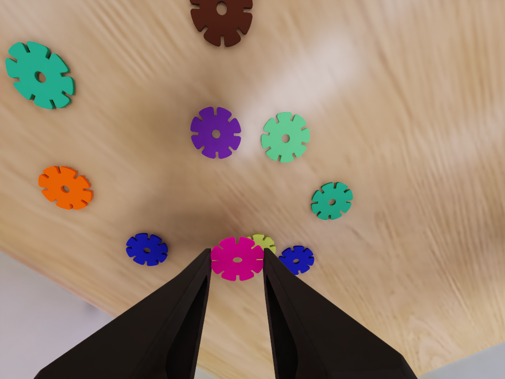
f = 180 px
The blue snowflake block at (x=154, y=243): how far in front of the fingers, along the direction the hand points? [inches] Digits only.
1.5

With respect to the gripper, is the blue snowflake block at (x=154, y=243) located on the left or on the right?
left

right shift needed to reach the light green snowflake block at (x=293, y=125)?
yes

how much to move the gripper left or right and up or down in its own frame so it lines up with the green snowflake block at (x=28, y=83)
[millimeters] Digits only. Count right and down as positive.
[-116, -96]

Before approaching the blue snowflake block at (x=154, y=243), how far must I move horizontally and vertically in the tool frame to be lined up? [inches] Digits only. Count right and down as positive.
[-2.7, 0.7]

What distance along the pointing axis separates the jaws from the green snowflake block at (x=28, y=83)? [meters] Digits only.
0.037

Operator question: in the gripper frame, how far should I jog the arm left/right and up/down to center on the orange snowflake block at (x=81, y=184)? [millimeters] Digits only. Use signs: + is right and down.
[-108, -34]

